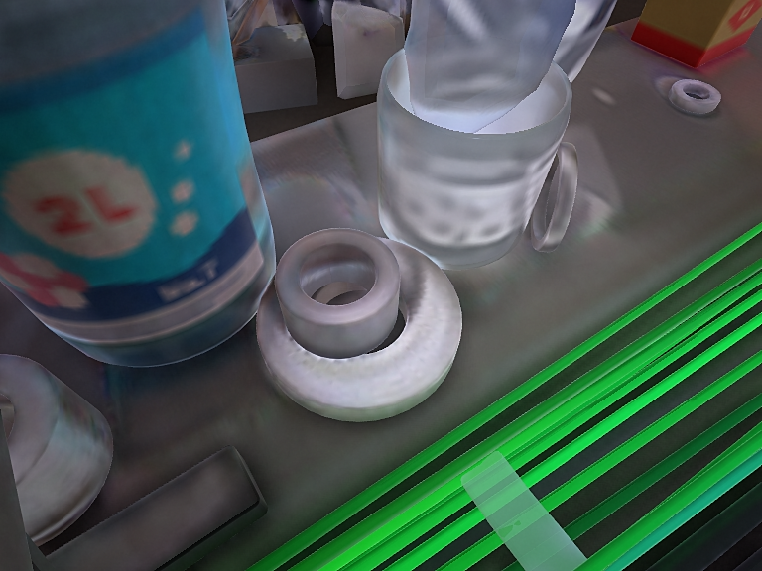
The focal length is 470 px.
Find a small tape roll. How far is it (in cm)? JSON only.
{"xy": [364, 259], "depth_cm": 21.8}
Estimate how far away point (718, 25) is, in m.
0.371
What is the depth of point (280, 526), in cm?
18.8
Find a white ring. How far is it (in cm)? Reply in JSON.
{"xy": [431, 304], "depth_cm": 23.2}
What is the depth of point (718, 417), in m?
0.217
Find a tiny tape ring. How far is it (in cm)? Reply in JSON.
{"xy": [693, 85], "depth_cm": 37.1}
